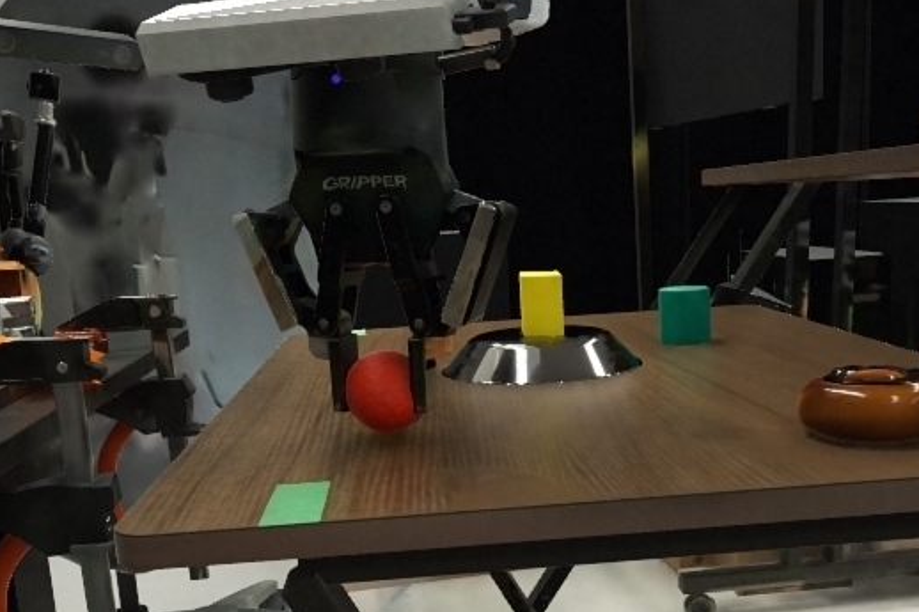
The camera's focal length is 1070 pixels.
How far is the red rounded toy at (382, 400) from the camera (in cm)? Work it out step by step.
True size ≈ 4.2 cm
Opposite edges: (369, 353), (391, 432)
Size in the image = √((391 − 369)² + (432 − 353)²) = 82 px
Depth = focal length × true size ÷ size in the image = 1070 × 4.2 ÷ 82 = 54.8 cm
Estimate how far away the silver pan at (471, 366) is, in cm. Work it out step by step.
True size ≈ 11.7 cm
Opposite edges: (454, 358), (629, 351)
Size in the image = √((629 − 454)² + (358 − 351)²) = 175 px
Depth = focal length × true size ÷ size in the image = 1070 × 11.7 ÷ 175 = 71.5 cm
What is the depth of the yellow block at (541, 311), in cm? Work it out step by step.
True size ≈ 4.3 cm
Opposite edges: (541, 271), (541, 337)
Size in the image = 337 − 271 = 66 px
Depth = focal length × true size ÷ size in the image = 1070 × 4.3 ÷ 66 = 69.7 cm
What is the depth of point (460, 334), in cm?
94.1
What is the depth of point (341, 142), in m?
0.481
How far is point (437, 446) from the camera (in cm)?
51.8
